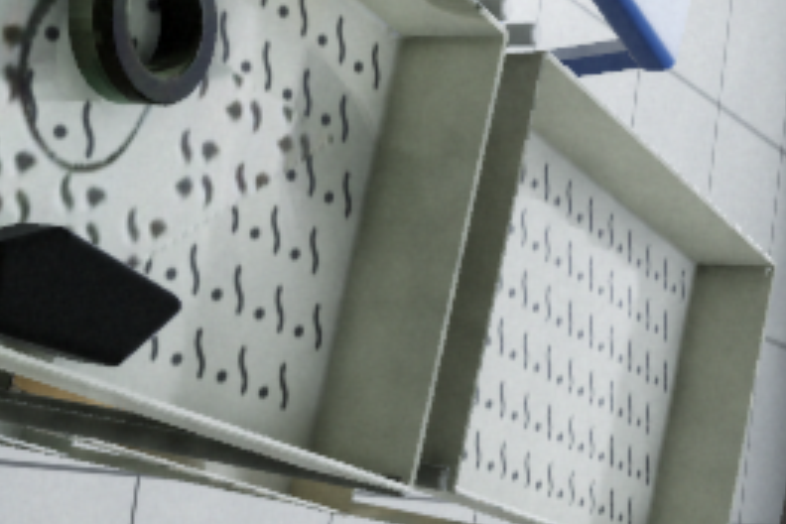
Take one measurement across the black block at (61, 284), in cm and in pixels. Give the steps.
Physical size ~ 3.7 cm
Edge pixels: (42, 350), (77, 232)
Size in pixels = sqrt((77 - 42)**2 + (350 - 232)**2) = 123 px
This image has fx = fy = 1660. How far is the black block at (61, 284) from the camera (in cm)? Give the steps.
Depth = focal length * physical size / size in pixels = 1660 * 3.7 / 123 = 49.9 cm
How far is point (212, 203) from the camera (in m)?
0.596
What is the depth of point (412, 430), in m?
0.643
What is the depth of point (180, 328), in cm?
58.7
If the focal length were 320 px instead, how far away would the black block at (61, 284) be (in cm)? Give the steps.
Depth = focal length * physical size / size in pixels = 320 * 3.7 / 123 = 9.6 cm
